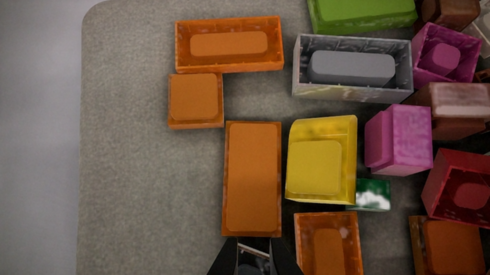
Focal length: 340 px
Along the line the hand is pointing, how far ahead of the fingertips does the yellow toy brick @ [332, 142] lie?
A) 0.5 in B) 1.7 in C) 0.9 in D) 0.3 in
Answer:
B
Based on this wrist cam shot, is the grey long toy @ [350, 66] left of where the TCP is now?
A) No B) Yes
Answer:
A
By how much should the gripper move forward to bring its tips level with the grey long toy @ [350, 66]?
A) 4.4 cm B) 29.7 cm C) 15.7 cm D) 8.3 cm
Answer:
D
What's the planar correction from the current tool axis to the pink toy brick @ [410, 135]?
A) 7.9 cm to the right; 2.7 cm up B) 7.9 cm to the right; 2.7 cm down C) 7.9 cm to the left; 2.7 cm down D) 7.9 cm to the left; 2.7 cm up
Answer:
A
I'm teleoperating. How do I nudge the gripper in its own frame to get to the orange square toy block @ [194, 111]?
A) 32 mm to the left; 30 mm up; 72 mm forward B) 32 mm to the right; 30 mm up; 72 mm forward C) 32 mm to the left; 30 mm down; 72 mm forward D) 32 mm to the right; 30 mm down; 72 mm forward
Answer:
A
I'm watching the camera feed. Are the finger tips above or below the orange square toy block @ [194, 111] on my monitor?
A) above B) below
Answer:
B
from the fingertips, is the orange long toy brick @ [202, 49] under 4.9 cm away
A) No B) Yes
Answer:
A
